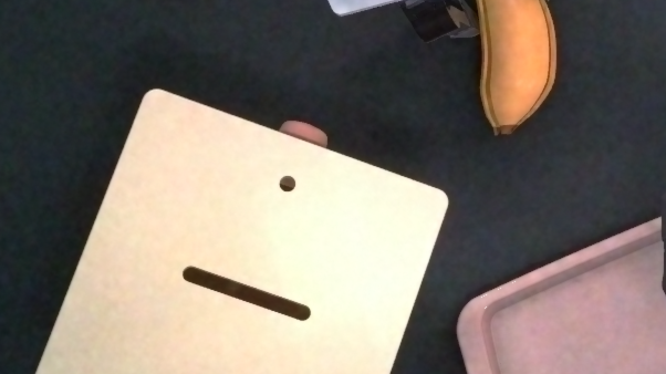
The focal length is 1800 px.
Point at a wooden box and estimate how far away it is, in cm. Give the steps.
Position in the image: (237, 331)
Opposite edges: (89, 232), (401, 340)
Apparent size = √((401 - 89)² + (340 - 232)²) = 330 px
Actual size ≈ 14.9 cm
Depth = focal length · actual size / apparent size = 1800 · 14.9 / 330 = 81.3 cm
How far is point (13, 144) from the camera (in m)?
0.920
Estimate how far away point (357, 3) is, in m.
0.850
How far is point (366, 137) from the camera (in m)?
0.951
